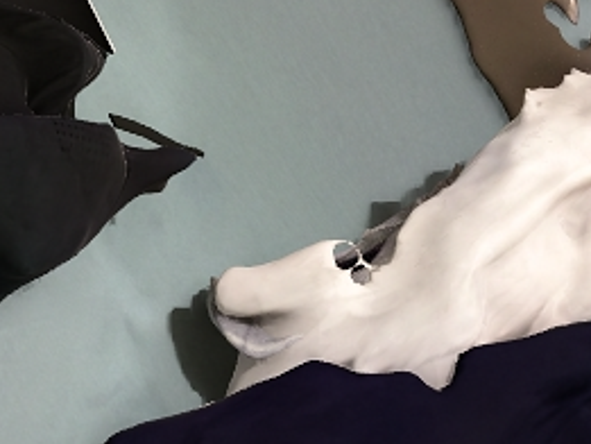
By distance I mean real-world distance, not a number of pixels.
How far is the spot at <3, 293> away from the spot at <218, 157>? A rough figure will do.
Roughly 0.2 meters in a straight line.
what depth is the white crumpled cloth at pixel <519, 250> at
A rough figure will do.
The depth is 2.5 meters.
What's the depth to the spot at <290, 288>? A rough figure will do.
The camera is 2.4 meters from the spot at <290, 288>.
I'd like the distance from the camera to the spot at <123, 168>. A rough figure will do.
It's 2.4 meters away.
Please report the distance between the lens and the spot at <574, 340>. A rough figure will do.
2.4 meters from the camera.
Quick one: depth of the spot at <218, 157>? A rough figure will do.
Roughly 2.5 meters.
